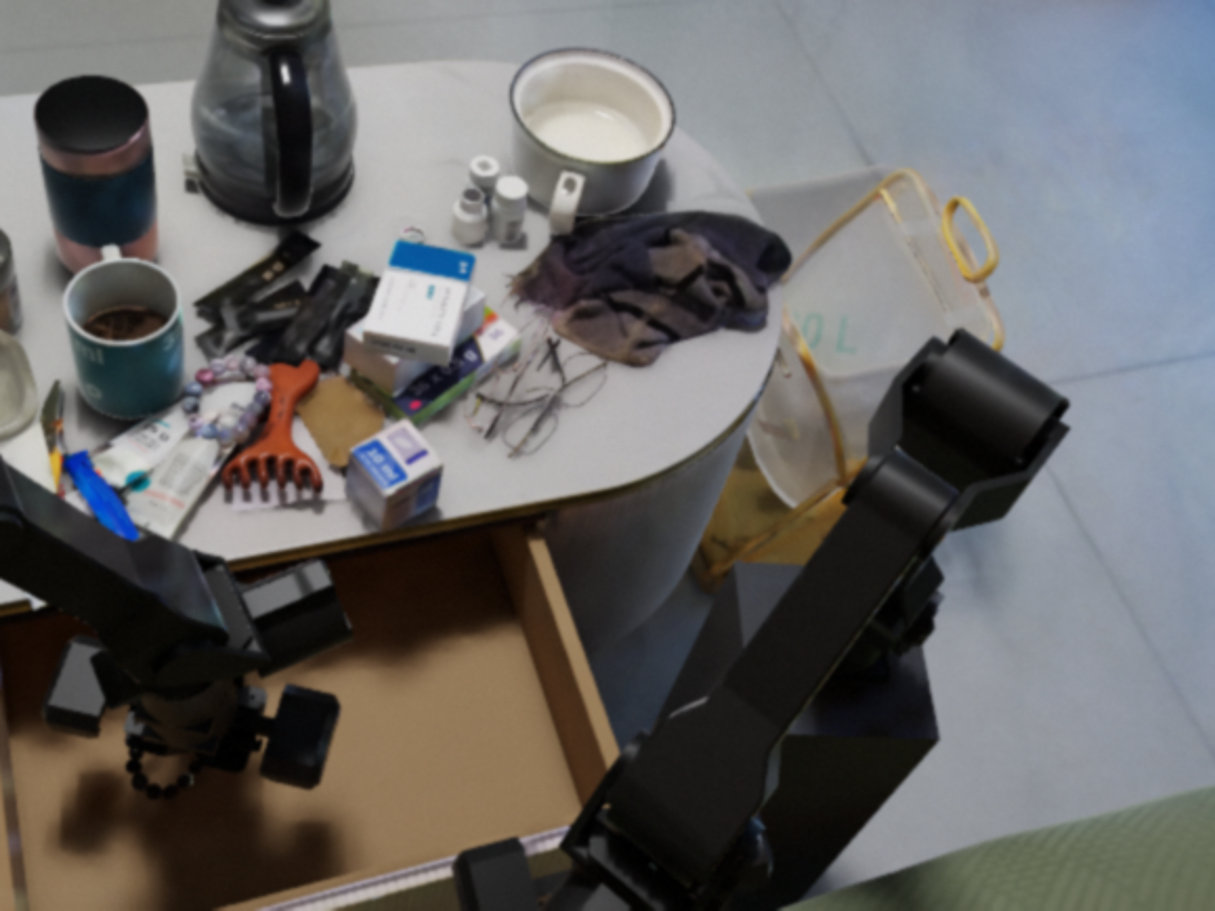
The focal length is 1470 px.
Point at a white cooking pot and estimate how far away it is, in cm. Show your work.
Position in the image: (586, 97)
Opposite edges: (549, 50), (627, 205)
Span in pixels = √((627 − 549)² + (205 − 50)²) = 174 px
Physical span ≈ 15.7 cm
Distance = focal length × physical span ÷ span in pixels = 1470 × 15.7 ÷ 174 = 132.6 cm
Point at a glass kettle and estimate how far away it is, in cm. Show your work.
Position in the image: (263, 47)
Opposite edges: (193, 90), (356, 102)
Span in pixels = √((356 − 193)² + (102 − 90)²) = 163 px
Physical span ≈ 12.8 cm
Distance = focal length × physical span ÷ span in pixels = 1470 × 12.8 ÷ 163 = 115.4 cm
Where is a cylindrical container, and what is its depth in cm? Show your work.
Position in the image: (108, 223)
Opposite edges: (48, 211), (157, 202)
Span in pixels = √((157 − 48)² + (211 − 202)²) = 109 px
Physical span ≈ 8.0 cm
Distance = focal length × physical span ÷ span in pixels = 1470 × 8.0 ÷ 109 = 107.9 cm
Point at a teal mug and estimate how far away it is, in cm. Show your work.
Position in the image: (145, 351)
Opposite edges: (120, 256), (129, 417)
Span in pixels = √((129 − 120)² + (417 − 256)²) = 161 px
Physical span ≈ 11.9 cm
Distance = focal length × physical span ÷ span in pixels = 1470 × 11.9 ÷ 161 = 108.7 cm
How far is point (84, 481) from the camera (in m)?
1.04
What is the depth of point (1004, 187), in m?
2.15
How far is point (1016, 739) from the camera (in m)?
1.61
